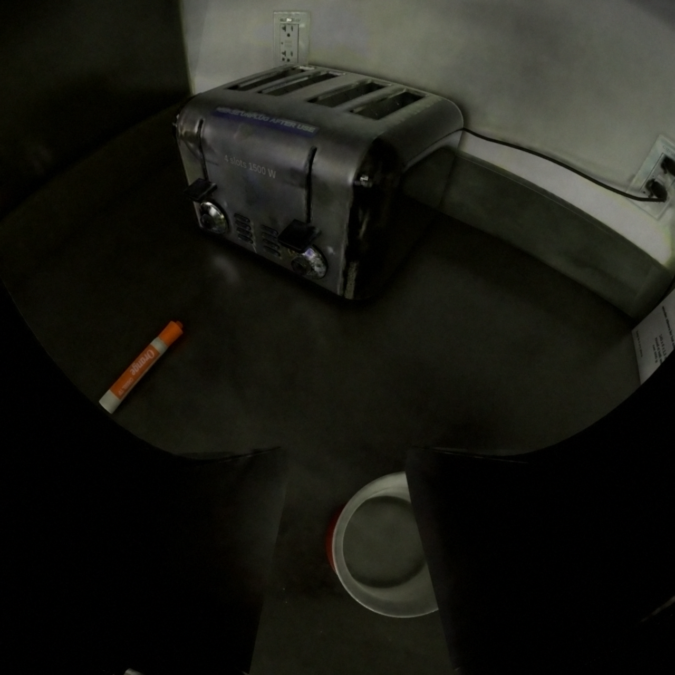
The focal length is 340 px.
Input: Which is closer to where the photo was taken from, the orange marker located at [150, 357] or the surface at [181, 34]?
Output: The orange marker located at [150, 357] is the nearer one.
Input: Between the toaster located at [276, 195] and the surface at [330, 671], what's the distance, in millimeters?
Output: 424 millimeters or so.
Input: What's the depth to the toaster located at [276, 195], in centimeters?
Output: The depth is 30.2 centimeters.
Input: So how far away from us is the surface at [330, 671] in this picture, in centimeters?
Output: It's about 18.3 centimeters away.
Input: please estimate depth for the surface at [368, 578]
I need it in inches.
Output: 8.9 inches or so.
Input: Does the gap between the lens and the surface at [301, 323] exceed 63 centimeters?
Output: no
